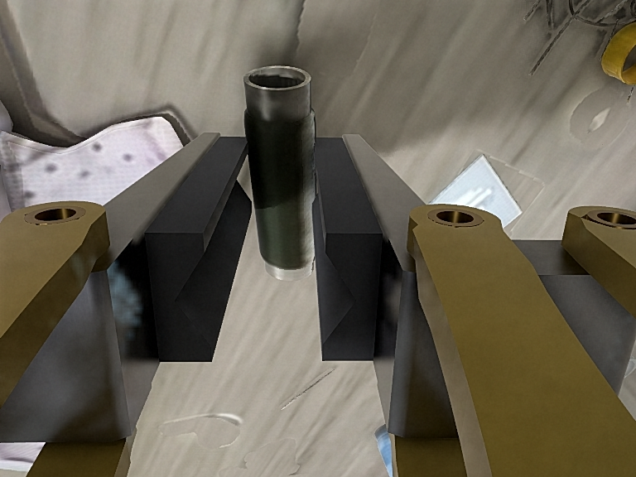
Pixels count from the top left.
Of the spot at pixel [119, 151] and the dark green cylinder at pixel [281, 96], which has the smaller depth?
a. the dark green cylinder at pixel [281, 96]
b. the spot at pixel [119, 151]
a.

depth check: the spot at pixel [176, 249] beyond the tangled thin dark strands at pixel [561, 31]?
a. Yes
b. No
b.

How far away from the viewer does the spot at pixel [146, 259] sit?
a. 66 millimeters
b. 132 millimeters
a.

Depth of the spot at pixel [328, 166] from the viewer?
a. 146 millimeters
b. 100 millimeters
b.

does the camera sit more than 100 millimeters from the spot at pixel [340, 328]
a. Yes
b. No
b.

